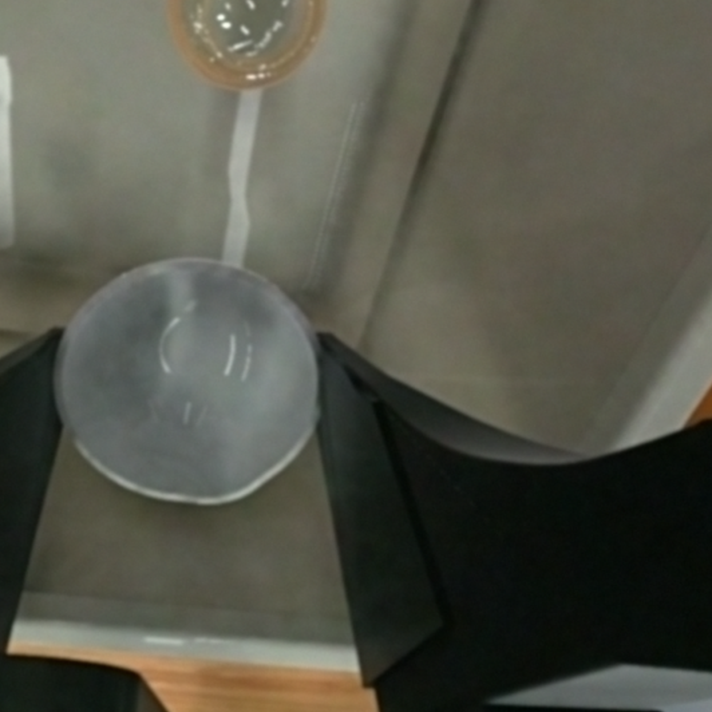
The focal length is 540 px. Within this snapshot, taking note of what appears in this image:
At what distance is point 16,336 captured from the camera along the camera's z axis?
0.185 metres

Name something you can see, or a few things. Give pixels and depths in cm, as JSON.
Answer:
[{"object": "bowl", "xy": [178, 394], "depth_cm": 14.9}]

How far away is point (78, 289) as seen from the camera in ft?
0.701

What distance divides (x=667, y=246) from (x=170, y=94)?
163 mm

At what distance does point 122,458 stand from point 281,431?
4.2cm

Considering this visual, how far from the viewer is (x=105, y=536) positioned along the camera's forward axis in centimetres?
14.9

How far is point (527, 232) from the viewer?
5.93 inches

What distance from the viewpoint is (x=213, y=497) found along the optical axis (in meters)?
0.145

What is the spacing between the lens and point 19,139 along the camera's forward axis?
17.6cm

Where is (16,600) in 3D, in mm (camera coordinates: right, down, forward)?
(-71, 48, 106)

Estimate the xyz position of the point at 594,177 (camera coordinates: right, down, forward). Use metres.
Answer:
(0.046, -0.043, 0.132)

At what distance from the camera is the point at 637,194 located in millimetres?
124

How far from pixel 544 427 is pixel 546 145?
67 millimetres

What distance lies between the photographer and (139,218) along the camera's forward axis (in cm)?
21.2

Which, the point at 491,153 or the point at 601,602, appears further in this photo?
the point at 491,153

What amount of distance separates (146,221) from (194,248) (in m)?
0.025
